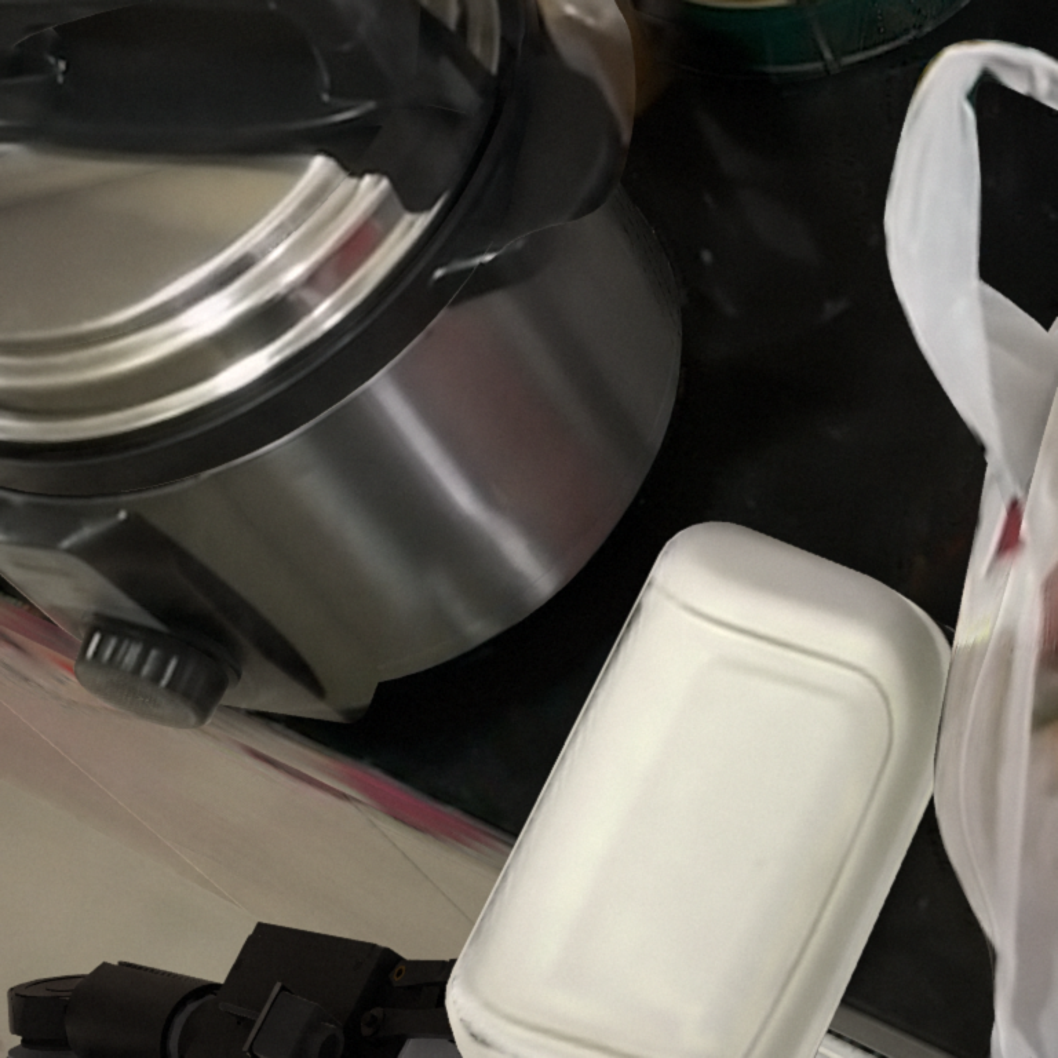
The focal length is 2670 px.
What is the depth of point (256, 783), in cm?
128.0
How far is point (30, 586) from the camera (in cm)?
90.9
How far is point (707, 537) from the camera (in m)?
0.876
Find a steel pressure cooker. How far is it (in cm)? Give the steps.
Pixel: (402, 498)
Edge pixels: (80, 683), (641, 213)
Size in pixels = √((641 - 80)² + (683 - 213)²) = 732 px
Physical size ≈ 25.8 cm
Distance from the camera = focal length · physical size / size in pixels = 2670 · 25.8 / 732 = 94.1 cm
